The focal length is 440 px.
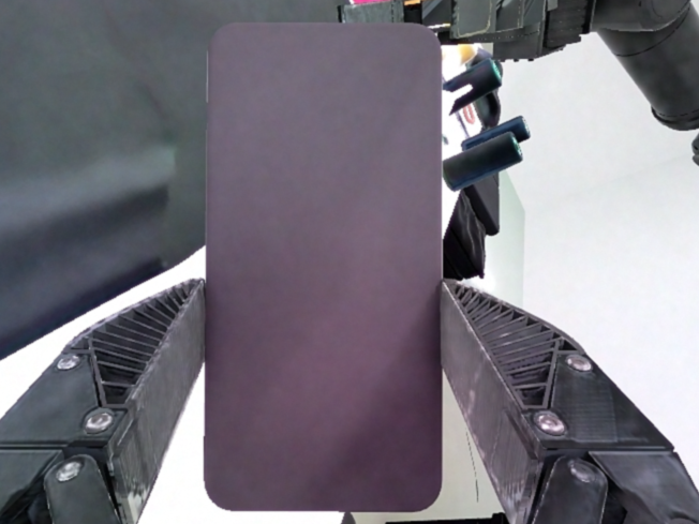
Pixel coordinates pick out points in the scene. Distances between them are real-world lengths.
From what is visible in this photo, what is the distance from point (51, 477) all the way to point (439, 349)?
108mm

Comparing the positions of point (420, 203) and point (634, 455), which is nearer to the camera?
point (634, 455)

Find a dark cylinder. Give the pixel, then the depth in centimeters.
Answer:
[488,158], 67.6 centimeters

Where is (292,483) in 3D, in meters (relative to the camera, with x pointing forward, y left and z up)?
(0.140, 0.019, -0.071)

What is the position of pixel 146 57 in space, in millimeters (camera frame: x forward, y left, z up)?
(262, 126, 127)

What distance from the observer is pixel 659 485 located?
7.5 centimetres

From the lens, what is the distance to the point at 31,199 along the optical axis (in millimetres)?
179

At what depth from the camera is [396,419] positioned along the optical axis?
0.468 ft

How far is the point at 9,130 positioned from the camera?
7.14 inches

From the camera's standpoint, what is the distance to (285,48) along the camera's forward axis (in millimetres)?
142

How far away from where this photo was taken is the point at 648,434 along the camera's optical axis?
85 millimetres

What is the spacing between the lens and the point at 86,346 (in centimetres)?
10.7

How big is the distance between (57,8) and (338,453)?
0.260 metres

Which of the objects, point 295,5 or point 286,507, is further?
point 295,5

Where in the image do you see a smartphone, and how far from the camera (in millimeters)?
(283, 322), 141 millimeters

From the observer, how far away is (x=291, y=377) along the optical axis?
0.461 feet

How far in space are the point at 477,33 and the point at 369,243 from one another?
18.4 cm

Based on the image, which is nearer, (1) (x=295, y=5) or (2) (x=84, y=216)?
(2) (x=84, y=216)

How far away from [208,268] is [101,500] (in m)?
0.083
